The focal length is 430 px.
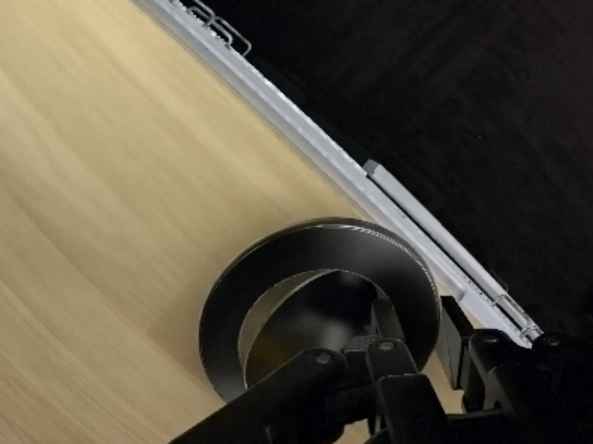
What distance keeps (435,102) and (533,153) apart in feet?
0.98

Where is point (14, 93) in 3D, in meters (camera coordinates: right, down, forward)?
(-0.135, -0.059, 0.169)

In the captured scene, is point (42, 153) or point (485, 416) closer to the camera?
point (485, 416)

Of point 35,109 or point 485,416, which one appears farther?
point 35,109

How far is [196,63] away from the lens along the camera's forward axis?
164 mm

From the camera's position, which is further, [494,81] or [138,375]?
[494,81]

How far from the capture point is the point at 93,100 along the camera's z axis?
168 millimetres

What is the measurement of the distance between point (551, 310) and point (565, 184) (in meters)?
0.36

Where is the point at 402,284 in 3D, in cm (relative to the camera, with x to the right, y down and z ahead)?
(3.6, 2.2, 14.5)

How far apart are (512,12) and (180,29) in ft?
3.37

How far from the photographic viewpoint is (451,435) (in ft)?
0.23

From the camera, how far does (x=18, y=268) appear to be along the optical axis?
7.37 inches

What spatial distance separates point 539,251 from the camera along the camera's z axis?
3.417 feet

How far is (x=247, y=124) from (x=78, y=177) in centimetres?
8.1

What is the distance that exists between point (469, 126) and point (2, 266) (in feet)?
3.33

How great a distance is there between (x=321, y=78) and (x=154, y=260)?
88.1 centimetres

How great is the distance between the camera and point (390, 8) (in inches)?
36.74

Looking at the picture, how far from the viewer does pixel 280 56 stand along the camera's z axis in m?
0.97

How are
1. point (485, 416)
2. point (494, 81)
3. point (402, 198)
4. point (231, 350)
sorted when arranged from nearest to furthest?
point (485, 416) → point (231, 350) → point (402, 198) → point (494, 81)

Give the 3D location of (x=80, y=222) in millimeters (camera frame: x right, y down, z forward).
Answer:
(-98, 1, 180)

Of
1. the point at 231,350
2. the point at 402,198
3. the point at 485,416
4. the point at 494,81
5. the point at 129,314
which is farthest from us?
the point at 494,81

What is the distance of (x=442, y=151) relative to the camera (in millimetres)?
1001

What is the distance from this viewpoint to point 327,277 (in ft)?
0.47
